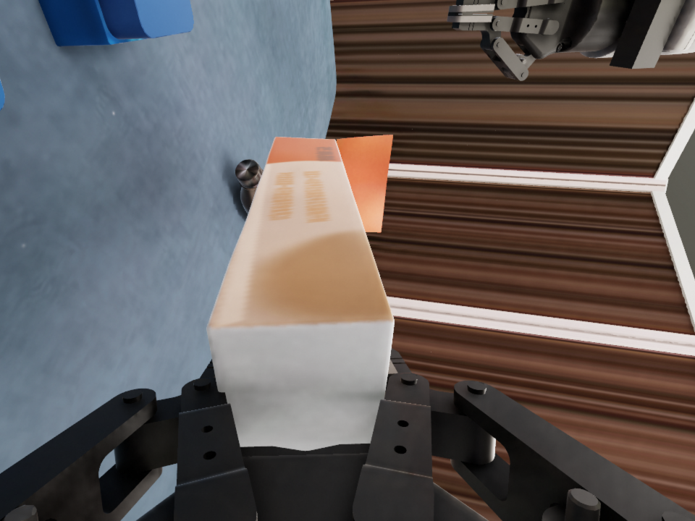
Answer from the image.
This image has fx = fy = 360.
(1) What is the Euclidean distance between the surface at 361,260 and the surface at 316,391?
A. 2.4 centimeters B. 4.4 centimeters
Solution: B
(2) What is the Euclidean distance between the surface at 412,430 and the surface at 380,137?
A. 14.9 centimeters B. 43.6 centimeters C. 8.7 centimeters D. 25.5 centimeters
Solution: D
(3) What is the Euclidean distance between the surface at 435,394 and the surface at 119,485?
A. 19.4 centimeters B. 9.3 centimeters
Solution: B
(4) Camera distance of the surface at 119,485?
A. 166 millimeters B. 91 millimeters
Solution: B
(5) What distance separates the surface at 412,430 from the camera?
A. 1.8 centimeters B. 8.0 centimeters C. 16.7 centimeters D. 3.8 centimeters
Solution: B
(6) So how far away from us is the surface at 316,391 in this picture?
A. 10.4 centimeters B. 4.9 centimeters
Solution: A
